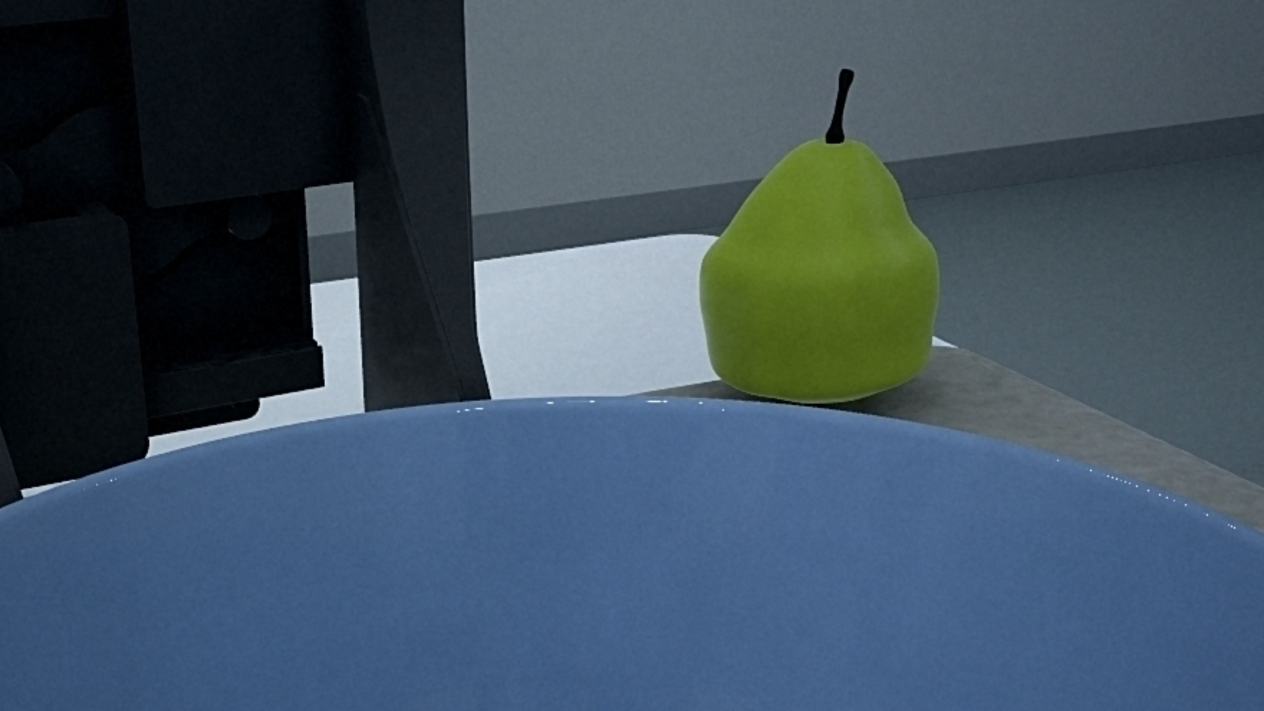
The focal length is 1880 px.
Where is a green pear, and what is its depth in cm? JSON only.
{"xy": [861, 315], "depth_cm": 51.4}
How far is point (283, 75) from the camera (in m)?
0.35
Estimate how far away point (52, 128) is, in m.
0.35
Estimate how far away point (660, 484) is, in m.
0.30
